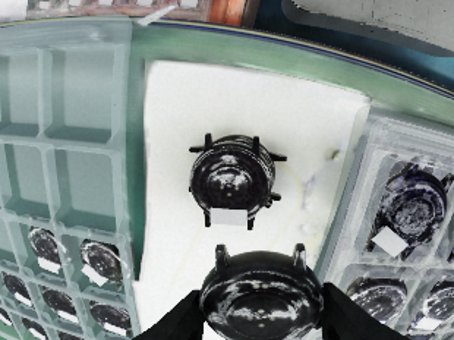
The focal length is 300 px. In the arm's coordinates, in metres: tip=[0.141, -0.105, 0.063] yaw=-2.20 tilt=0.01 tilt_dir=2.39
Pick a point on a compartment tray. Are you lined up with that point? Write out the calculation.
Compartment tray: at (50, 141)
Spot straight below the gripper: (261, 200)
Error right in the picture ~ -0.129 m
Error up in the picture ~ 0.050 m
Picture right, in the arm's axes = (cos(yaw), sin(yaw)) = (cos(-2.20), sin(-2.20)) = (-0.589, -0.808)
Picture up, in the arm's axes = (-sin(yaw), cos(yaw)) = (0.808, -0.589)
Move = error right * picture right + error up * picture up = -0.129 * (-0.589, -0.808) + 0.050 * (0.808, -0.589) = (0.116, 0.075) m
New position = tip + move = (0.141, -0.105) + (0.116, 0.075) = (0.257, -0.030) m
Length of the move = sqrt(0.116**2 + 0.075**2) = 0.138 m
Lined up (within 0.02 m)? 0.138 >= 0.02, so no
